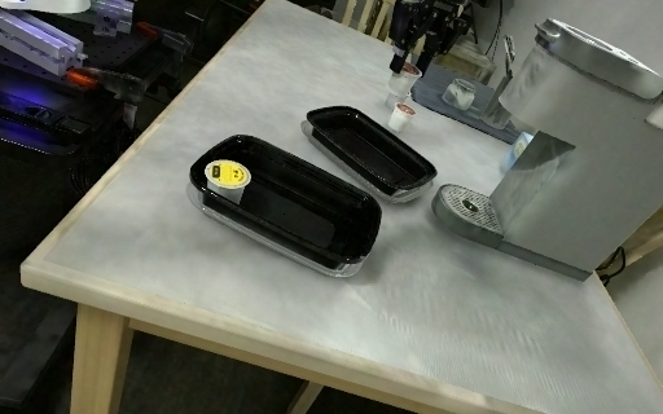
[request] Guess how far the drip tray at (x=461, y=216) is from the lens.
[A] 670 mm
[B] 961 mm
[C] 467 mm
[reply] [A] 670 mm
[request] What depth does the camera see the clear glass jar at (x=456, y=95) at?
[A] 593 mm
[B] 2201 mm
[C] 308 mm
[D] 1143 mm
[reply] [D] 1143 mm
[request] Based on this photo, what's the distance between the white coffee pod at (x=398, y=84) and pixel (x=517, y=201)?
[A] 119 mm
[B] 261 mm
[reply] [B] 261 mm
[request] Tell me the distance from the viewpoint to the grey coffee maker at (x=597, y=172).
[A] 401 mm
[B] 267 mm
[C] 602 mm
[D] 178 mm
[reply] [C] 602 mm
[request] How far is pixel (x=378, y=7) located from the empty black box at (x=359, y=153)?
[A] 3412 mm
[B] 1715 mm
[reply] [B] 1715 mm
